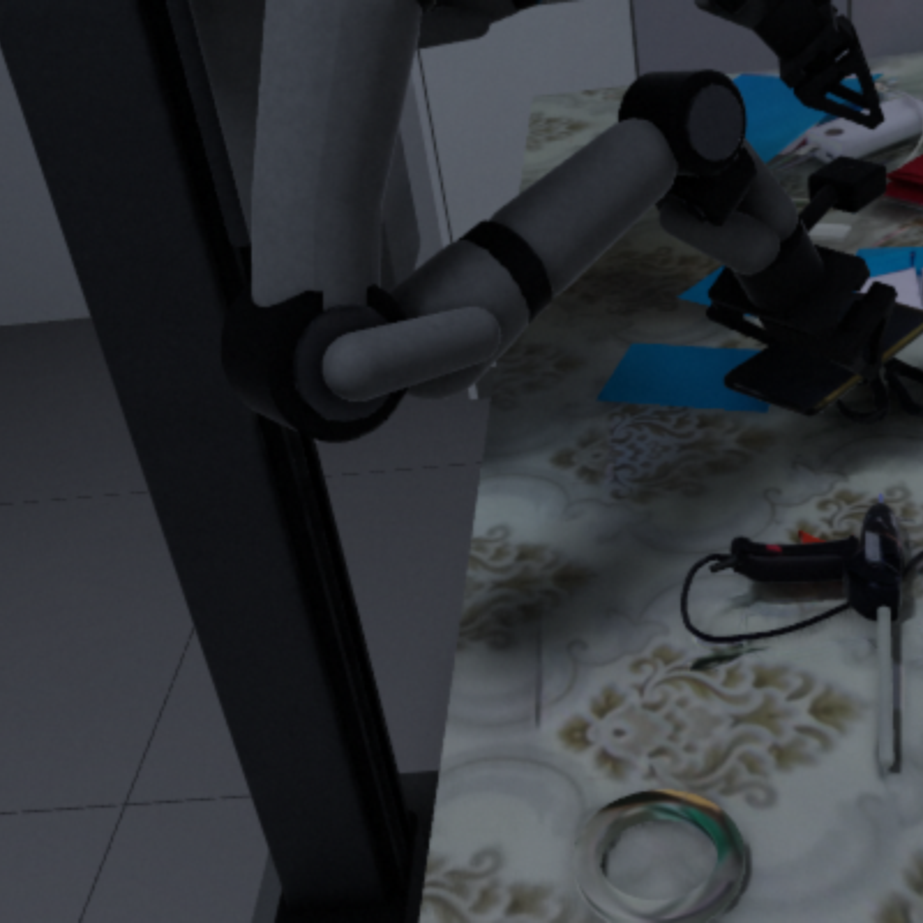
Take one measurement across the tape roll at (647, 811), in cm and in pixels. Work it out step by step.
Real size ≈ 9.2 cm
Edge pixels: (574, 856), (744, 856)
Size in the image = 744 - 574 = 170 px
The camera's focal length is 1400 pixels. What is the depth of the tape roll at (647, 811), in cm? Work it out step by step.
Distance = focal length * real size / size in the image = 1400 * 9.2 / 170 = 75.8 cm
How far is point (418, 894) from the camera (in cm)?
141.7
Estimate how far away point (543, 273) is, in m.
0.801
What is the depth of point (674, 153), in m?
0.850
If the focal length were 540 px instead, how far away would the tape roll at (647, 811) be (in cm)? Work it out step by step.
Distance = focal length * real size / size in the image = 540 * 9.2 / 170 = 29.2 cm
